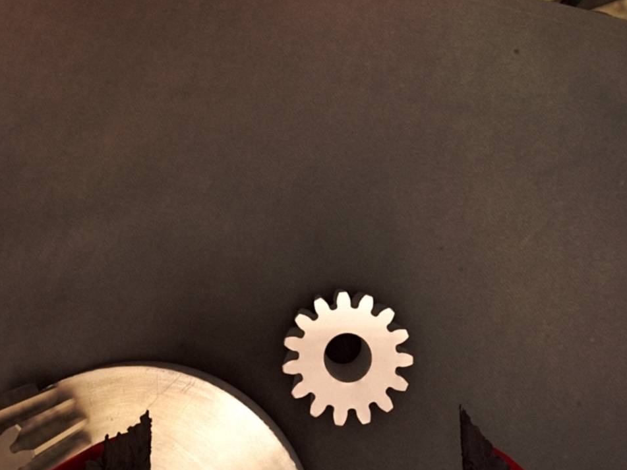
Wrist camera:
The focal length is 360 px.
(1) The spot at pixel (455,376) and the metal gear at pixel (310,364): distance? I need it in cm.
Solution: 6.2 centimetres
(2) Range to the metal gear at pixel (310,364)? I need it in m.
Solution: 0.114 metres
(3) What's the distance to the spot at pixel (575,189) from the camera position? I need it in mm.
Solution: 146 millimetres
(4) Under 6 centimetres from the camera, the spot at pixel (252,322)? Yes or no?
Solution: no
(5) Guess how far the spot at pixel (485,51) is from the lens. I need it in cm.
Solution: 15.4 centimetres
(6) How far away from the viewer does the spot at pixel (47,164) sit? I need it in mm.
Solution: 149 millimetres
